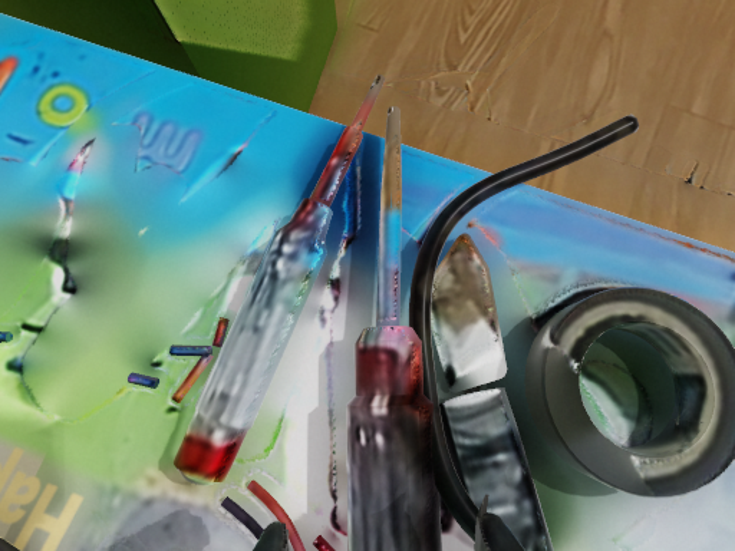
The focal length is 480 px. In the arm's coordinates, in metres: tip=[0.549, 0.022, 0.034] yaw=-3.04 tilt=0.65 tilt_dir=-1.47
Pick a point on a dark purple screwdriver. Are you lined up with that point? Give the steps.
Dark purple screwdriver: at (386, 481)
Spot straight below the gripper: (381, 513)
Error right in the picture ≈ 0.002 m
Error up in the picture ≈ 0.007 m
Picture right, in the arm's axes = (cos(yaw), sin(yaw)) = (cos(-3.04), sin(-3.04)) = (-0.995, -0.101)
Picture up, in the arm's axes = (-sin(yaw), cos(yaw)) = (0.101, -0.995)
Move = error right × picture right + error up × picture up = 0.002 × (-0.995, -0.101) + 0.007 × (0.101, -0.995) = (-0.001, -0.007) m
Target = tip + move = (0.549, 0.022) + (-0.001, -0.007) = (0.548, 0.015) m
Distance to move = √((-0.001)² + (-0.007)²) = 0.007 m
Lined up (within 0.02 m)? 0.007 < 0.02, so yes
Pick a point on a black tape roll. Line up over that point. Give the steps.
Black tape roll: at (663, 317)
Spot straight below the gripper: (381, 513)
Error right in the picture ≈ 0.077 m
Error up in the picture ≈ 0.046 m
Picture right, in the arm's axes = (cos(yaw), sin(yaw)) = (cos(-3.04), sin(-3.04)) = (-0.995, -0.101)
Picture up, in the arm's axes = (-sin(yaw), cos(yaw)) = (0.101, -0.995)
Move = error right × picture right + error up × picture up = 0.077 × (-0.995, -0.101) + 0.046 × (0.101, -0.995) = (-0.072, -0.054) m
Target = tip + move = (0.549, 0.022) + (-0.072, -0.054) = (0.477, -0.032) m
Distance to move = √((-0.072)² + (-0.054)²) = 0.090 m
Lined up before the move (within 0.02 m)? 0.090 ≥ 0.02, so no
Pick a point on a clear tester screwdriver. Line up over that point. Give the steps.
Clear tester screwdriver: at (270, 310)
Spot straight below the gripper: (381, 513)
Error right in the picture ≈ -0.030 m
Error up in the picture ≈ 0.049 m
Picture right, in the arm's axes = (cos(yaw), sin(yaw)) = (cos(-3.04), sin(-3.04)) = (-0.995, -0.101)
Picture up, in the arm's axes = (-sin(yaw), cos(yaw)) = (0.101, -0.995)
Move = error right × picture right + error up × picture up = -0.030 × (-0.995, -0.101) + 0.049 × (0.101, -0.995) = (0.035, -0.046) m
Target = tip + move = (0.549, 0.022) + (0.035, -0.046) = (0.584, -0.024) m
Distance to move = √(0.035² + (-0.046)²) = 0.058 m
Lined up before the move (within 0.02 m)? 0.058 ≥ 0.02, so no
